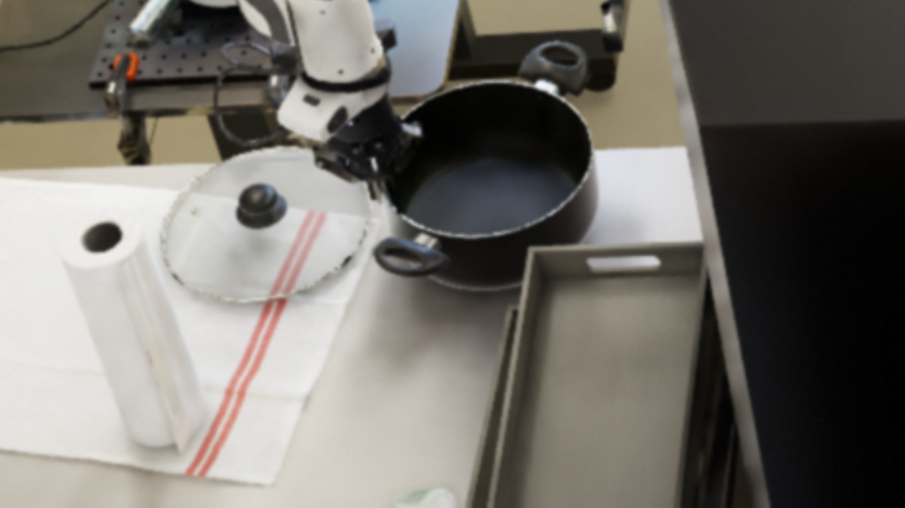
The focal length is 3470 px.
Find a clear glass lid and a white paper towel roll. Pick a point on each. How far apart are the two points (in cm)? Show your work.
Clear glass lid: pixel (276, 208), depth ≈ 396.0 cm
White paper towel roll: pixel (93, 243), depth ≈ 365.0 cm
Difference in the image plane ≈ 19.3 cm
Depth difference = 396.0 − 365.0 = 31.0 cm
Total distance = √(difference in the image plane² + depth difference²) = √(19.3² + 31.0²) = 36.5 cm
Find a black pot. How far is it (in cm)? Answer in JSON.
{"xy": [484, 210], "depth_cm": 393.3}
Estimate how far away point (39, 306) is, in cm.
397.6
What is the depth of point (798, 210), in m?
2.875
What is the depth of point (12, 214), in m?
4.101
